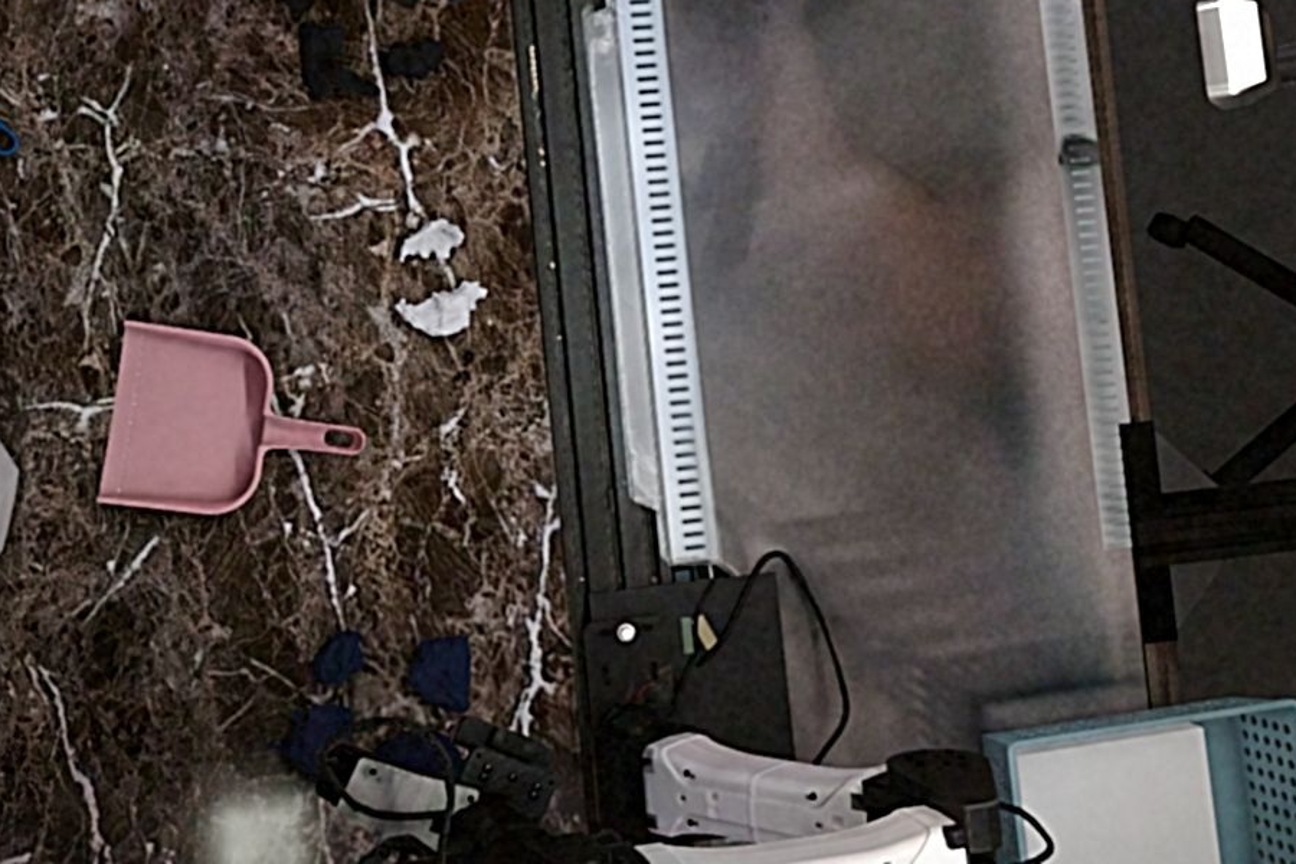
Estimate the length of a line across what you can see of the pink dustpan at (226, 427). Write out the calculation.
Actual size ≈ 20.1 cm
Opposite edges: (113, 411), (362, 448)
Apparent size = √((362 − 113)² + (448 − 411)²) = 252 px
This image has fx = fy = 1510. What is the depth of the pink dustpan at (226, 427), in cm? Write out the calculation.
Depth = focal length × actual size ÷ apparent size = 1510 × 20.1 ÷ 252 = 120.4 cm
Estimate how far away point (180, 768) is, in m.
1.188
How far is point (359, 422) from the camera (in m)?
1.224
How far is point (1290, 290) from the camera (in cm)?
205.2
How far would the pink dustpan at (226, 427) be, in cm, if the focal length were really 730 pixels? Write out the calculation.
Depth = focal length × actual size ÷ apparent size = 730 × 20.1 ÷ 252 = 58.2 cm
